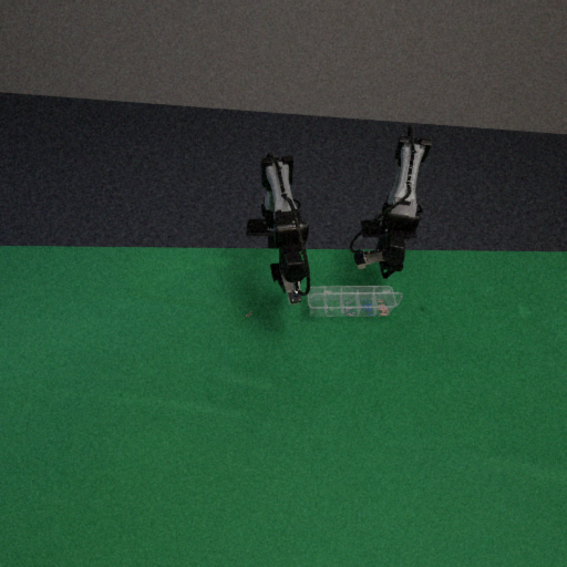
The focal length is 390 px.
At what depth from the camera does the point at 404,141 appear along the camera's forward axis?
1126 millimetres

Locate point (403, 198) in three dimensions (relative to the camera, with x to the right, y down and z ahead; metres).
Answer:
(0.320, -0.225, 1.031)

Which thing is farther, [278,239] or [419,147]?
[419,147]

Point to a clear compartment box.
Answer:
(338,300)

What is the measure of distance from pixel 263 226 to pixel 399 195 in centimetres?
59.7

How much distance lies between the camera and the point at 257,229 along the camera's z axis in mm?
1523

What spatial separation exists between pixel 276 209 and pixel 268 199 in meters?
0.32

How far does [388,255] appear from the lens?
43.51 inches

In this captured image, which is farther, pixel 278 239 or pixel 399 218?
pixel 399 218

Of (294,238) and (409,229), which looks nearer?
(294,238)

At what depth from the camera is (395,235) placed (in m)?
1.11

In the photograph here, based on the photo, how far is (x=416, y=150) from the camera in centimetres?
110.9

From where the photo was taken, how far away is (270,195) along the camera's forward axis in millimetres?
1267

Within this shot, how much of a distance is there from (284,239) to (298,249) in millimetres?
46

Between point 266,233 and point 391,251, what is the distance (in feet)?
1.90

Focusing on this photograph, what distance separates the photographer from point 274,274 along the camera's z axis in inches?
44.38

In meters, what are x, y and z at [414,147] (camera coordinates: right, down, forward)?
(0.380, -0.393, 1.121)

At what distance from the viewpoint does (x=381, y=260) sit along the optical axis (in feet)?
3.98
